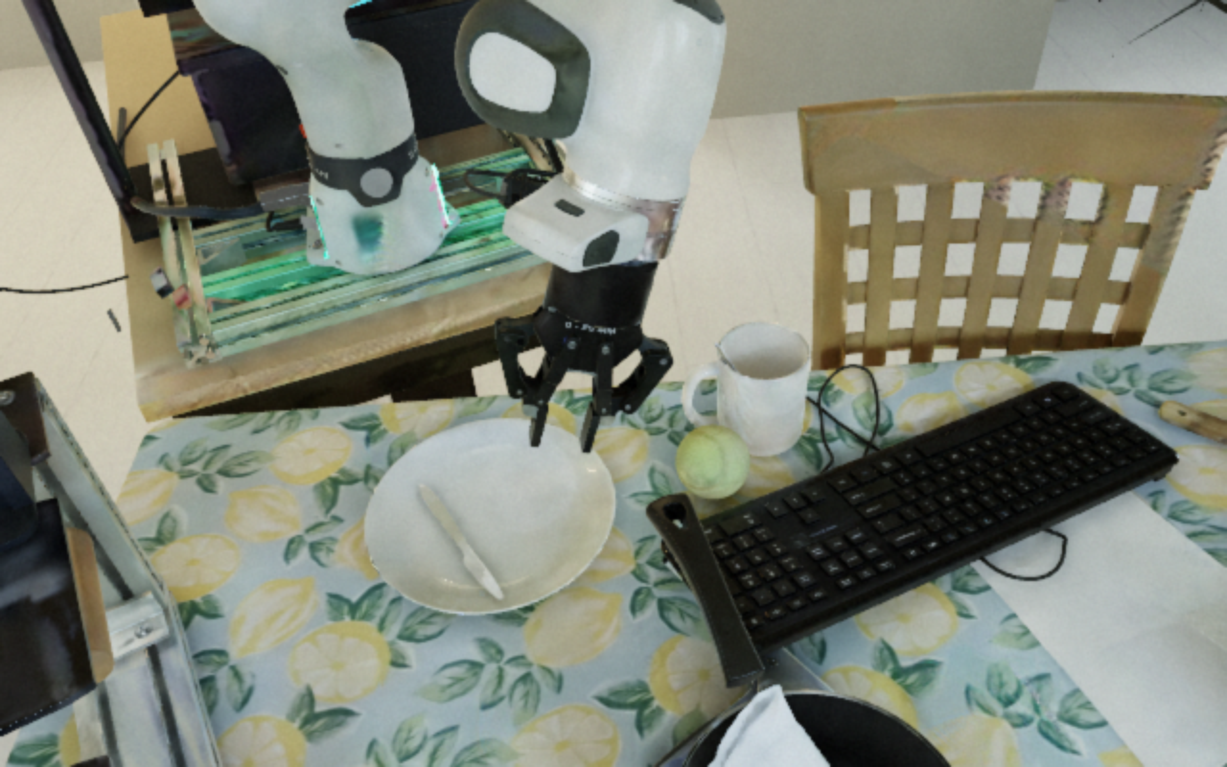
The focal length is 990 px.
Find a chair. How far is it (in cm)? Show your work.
Pixel: (1143, 150)
Edges: (815, 235), (1188, 214)
Apparent span = sqrt((1188 - 815)^2 + (235 - 214)^2) = 374 px
Real span ≈ 38.0 cm
Distance = focal length * real span / apparent span = 990 * 38.0 / 374 = 100.6 cm
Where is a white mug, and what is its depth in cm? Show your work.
Pixel: (781, 380)
Edges: (684, 380), (807, 393)
Apparent span = sqrt((807 - 684)^2 + (393 - 380)^2) = 124 px
Real span ≈ 11.1 cm
Distance = focal length * real span / apparent span = 990 * 11.1 / 124 = 88.6 cm
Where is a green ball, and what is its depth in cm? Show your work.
Pixel: (710, 447)
Edges: (674, 461), (749, 461)
Apparent span = 749 - 674 = 75 px
Real span ≈ 6.5 cm
Distance = focal length * real span / apparent span = 990 * 6.5 / 75 = 85.8 cm
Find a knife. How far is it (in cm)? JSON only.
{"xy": [430, 497], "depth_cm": 88.2}
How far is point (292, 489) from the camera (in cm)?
92.8
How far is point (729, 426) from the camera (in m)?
0.915
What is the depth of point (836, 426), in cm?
94.9
